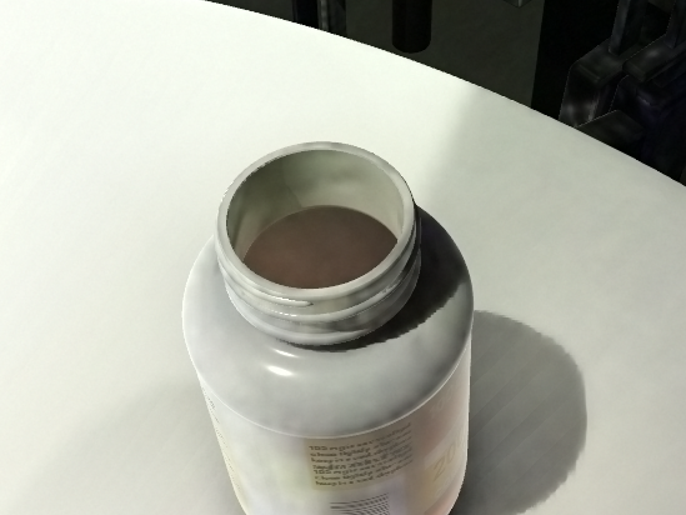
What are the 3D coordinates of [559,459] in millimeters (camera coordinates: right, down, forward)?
(51, 48, 277)

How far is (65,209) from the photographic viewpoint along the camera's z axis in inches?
13.12

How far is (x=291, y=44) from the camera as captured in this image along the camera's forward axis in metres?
0.368

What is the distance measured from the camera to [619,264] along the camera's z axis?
30.9 centimetres

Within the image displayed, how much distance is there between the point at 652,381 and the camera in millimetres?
288

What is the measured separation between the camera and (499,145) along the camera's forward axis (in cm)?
33.7

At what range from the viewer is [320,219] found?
24.7 centimetres

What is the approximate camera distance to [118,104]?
0.357 m

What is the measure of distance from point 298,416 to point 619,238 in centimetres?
14.0

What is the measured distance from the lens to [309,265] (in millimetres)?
260

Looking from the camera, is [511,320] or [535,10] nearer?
[511,320]

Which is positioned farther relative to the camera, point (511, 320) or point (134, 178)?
point (134, 178)

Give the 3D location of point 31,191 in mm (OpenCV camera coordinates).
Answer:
(-91, -19, 338)

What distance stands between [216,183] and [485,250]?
80mm

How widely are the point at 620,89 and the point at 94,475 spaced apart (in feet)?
0.882

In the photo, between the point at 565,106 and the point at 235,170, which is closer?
the point at 235,170

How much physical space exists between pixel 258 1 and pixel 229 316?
1.812 meters
